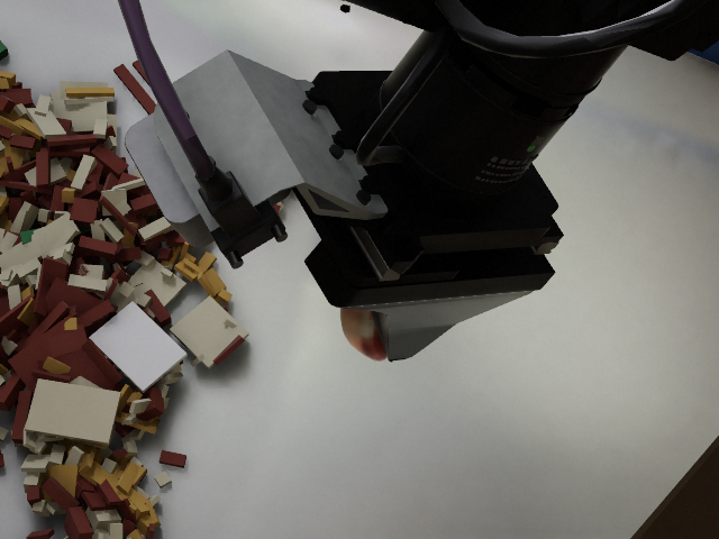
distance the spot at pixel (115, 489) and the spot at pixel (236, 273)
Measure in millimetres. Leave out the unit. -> 114
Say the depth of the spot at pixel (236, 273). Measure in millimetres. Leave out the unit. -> 1092
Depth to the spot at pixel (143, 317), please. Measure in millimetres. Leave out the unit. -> 1065
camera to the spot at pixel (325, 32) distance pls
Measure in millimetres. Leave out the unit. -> 1148
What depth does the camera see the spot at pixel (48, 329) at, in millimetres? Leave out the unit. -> 1060
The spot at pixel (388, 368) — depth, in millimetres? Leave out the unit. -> 1071
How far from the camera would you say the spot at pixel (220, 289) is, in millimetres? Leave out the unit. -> 1084
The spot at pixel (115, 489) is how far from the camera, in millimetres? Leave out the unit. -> 1036
